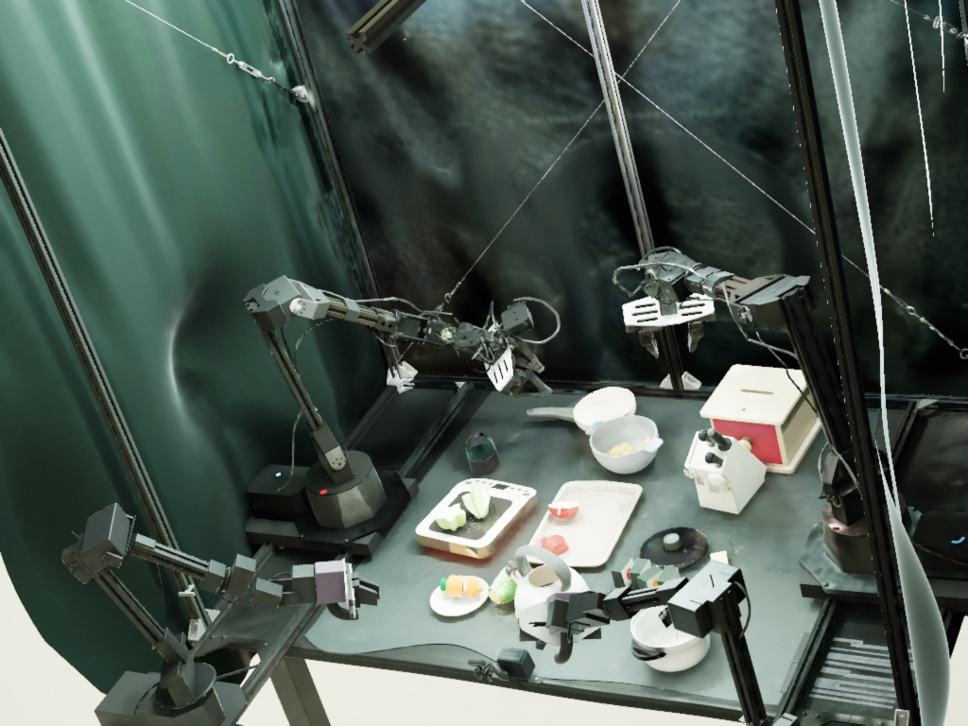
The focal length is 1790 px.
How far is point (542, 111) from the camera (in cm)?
305.6
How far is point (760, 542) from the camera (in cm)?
286.0
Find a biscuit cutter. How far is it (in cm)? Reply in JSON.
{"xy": [486, 451], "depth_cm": 324.7}
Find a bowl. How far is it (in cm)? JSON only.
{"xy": [622, 428], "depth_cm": 316.8}
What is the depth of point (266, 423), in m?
3.228
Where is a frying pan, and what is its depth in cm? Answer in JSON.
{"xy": [600, 408], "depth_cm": 329.1}
